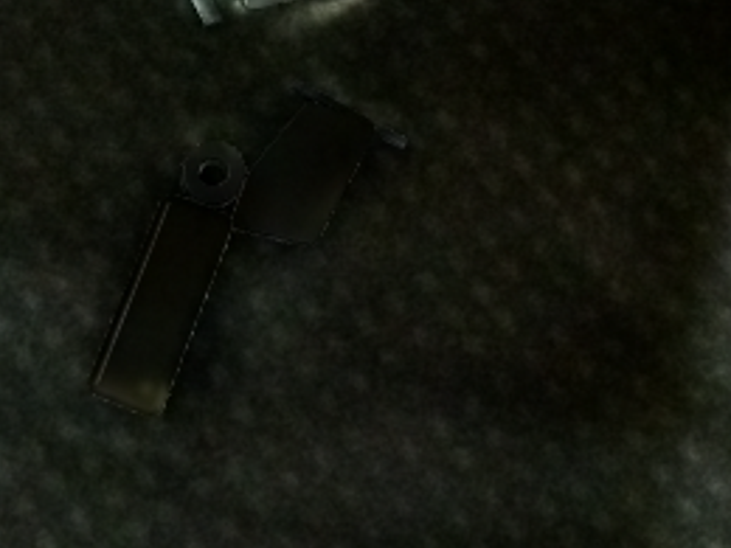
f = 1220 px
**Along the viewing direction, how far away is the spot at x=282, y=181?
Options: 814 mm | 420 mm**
814 mm

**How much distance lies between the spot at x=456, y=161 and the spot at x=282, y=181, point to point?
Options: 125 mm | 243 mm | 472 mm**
125 mm

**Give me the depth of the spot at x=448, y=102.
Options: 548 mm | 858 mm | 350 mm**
858 mm

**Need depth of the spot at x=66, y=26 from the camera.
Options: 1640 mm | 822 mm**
822 mm

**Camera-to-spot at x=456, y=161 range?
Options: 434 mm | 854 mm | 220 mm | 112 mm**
854 mm

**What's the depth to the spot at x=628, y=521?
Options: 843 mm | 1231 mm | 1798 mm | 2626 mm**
843 mm

